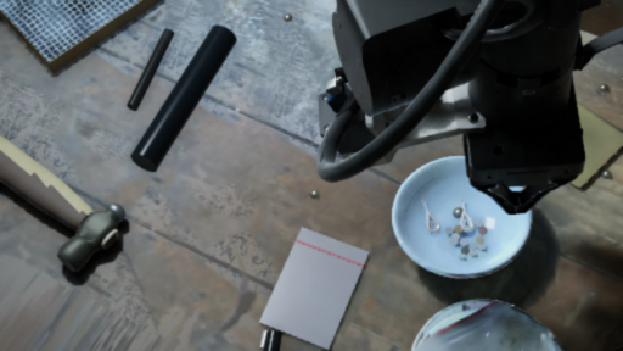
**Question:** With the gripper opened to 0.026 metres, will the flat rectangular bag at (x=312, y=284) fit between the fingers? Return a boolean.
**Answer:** false

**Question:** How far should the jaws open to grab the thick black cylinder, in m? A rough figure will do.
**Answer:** 0.02 metres

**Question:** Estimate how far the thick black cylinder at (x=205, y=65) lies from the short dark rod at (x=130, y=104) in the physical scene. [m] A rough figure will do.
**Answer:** 0.06 metres

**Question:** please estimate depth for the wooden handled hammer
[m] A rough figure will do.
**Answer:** 0.95 metres

